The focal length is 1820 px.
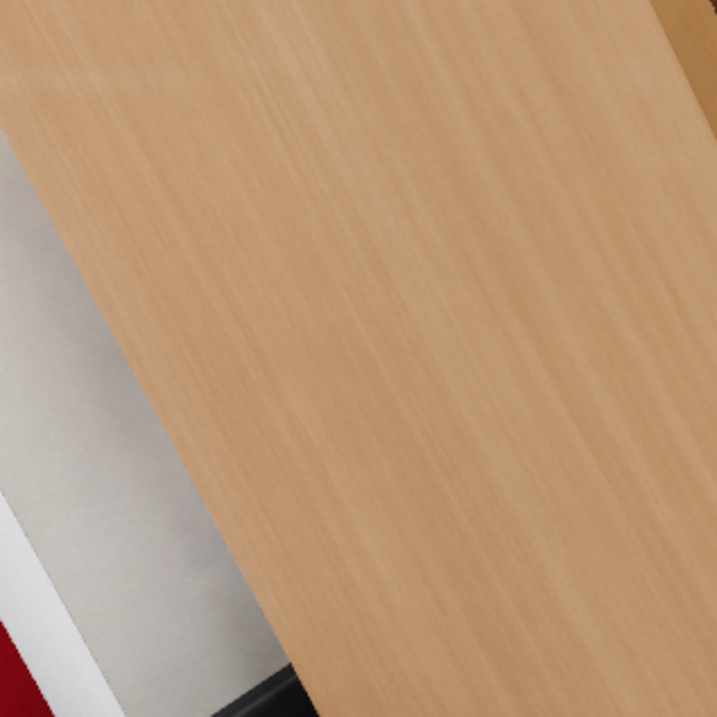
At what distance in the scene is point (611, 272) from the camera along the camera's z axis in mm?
378

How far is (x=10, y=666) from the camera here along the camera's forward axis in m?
0.795

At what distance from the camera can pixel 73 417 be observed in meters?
0.651

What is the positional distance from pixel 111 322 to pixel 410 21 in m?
0.241

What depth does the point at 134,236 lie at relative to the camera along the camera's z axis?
0.560 metres

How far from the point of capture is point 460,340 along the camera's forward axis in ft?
1.436

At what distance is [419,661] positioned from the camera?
541 mm

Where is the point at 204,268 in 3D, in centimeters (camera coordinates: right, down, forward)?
(-4.5, -2.6, 53.1)

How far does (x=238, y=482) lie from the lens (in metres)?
0.586

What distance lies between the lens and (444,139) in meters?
0.404

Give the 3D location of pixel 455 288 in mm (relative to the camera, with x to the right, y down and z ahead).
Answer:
(23, -16, 428)

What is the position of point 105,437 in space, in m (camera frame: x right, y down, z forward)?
(-0.091, 0.029, 0.655)

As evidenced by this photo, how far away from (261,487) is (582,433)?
0.593 feet

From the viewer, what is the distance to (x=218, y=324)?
1.779ft
